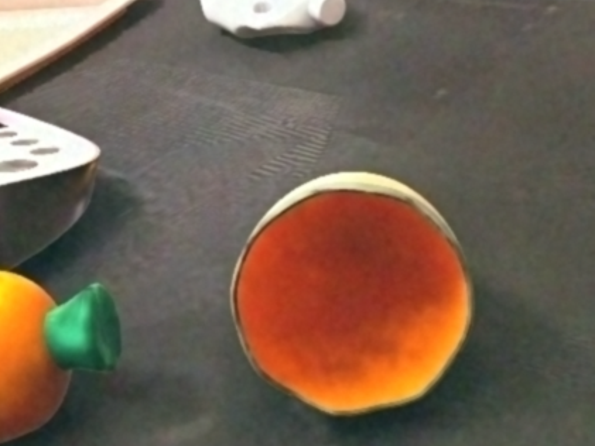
I want to know how far point x=413, y=306 is from the camera. Give it in metres. Just the number.
Answer:
0.207
Point x=173, y=354 to point x=433, y=216, how far? Give it in metres. Just the number.
Answer:
0.079
Can you tell how far point x=52, y=95 is from the camera? Give it in metres. Just the number.
Answer:
0.409
